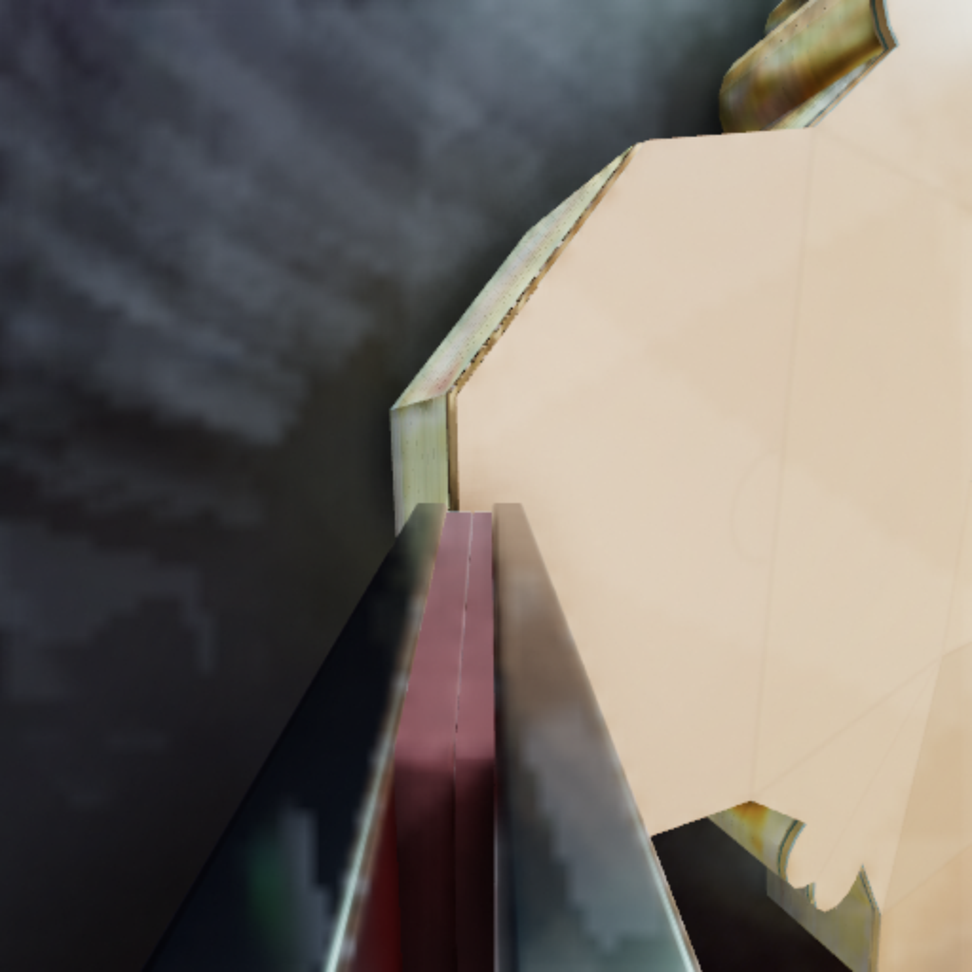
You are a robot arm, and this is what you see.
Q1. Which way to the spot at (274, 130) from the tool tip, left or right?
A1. left

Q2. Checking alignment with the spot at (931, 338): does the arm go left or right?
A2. right

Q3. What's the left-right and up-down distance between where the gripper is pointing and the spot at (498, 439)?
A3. right by 0.3 centimetres, up by 1.7 centimetres

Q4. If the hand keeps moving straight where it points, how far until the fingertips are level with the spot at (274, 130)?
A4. 3.8 centimetres

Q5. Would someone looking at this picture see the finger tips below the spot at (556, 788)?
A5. no

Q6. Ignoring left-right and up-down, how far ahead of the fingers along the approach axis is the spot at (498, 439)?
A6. 1.1 centimetres

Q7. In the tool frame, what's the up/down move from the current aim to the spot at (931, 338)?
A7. up by 2.7 centimetres

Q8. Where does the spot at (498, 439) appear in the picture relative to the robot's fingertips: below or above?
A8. above

